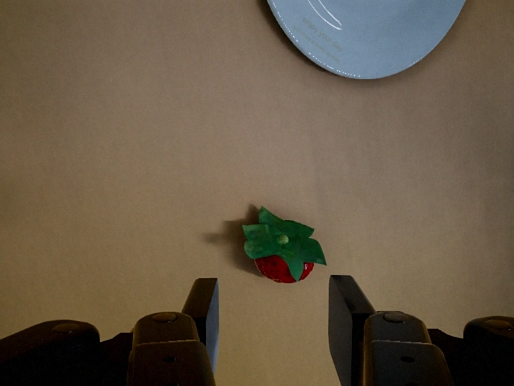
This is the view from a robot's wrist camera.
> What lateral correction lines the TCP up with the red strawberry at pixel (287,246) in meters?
right 0.012
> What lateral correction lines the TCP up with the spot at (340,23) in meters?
right 0.041
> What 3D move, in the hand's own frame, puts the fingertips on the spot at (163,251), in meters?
left 0.054 / down 0.010 / forward 0.129
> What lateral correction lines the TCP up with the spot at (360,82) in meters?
right 0.056
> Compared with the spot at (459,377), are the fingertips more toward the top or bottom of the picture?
top
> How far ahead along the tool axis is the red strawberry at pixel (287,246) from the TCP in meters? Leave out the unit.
0.136
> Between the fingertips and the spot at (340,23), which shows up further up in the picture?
the spot at (340,23)
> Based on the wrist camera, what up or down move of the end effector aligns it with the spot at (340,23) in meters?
up 0.111
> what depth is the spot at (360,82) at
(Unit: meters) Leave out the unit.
0.323
